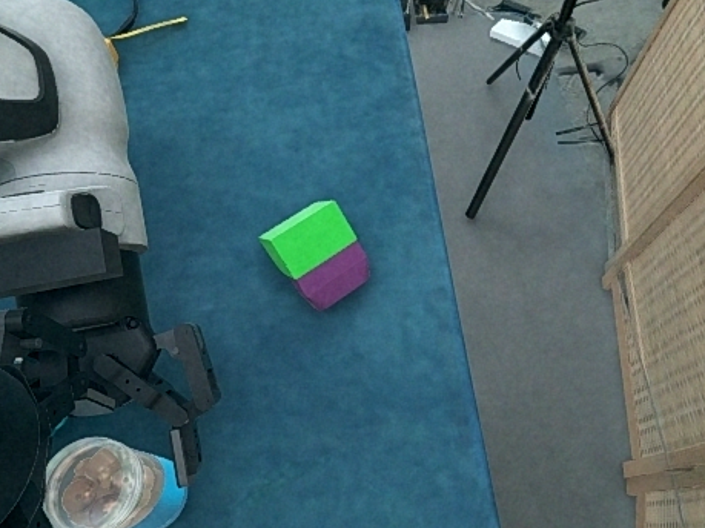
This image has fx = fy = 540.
Operator: What distance separates the jar at x=152, y=511 from the camera, in cm? Just the number.
Robot: 35.9
Operator: Are the camera and the tripod stand at x=559, y=20 separated by more than 200 centimetres?
Robot: no
Operator: Looking at this photo, what's the depth of the spot at pixel x=191, y=355, in cm? Just the number.
Robot: 36.7
Operator: Give the depth of the purple brick at x=324, y=287 relative to the camera. Answer in cm. Just the number.
Robot: 45.2
Operator: Compare the depth of the spot at pixel x=628, y=117 and the spot at pixel x=670, y=33. Which is farther?
Robot: spot at pixel x=628, y=117
Operator: What's the distance to the spot at pixel x=129, y=174 from the camera position, in cm? Just the number.
Robot: 38.4
Operator: At what distance from the camera does the spot at pixel x=658, y=407 appear, in cm? Just the number.
Robot: 101.2
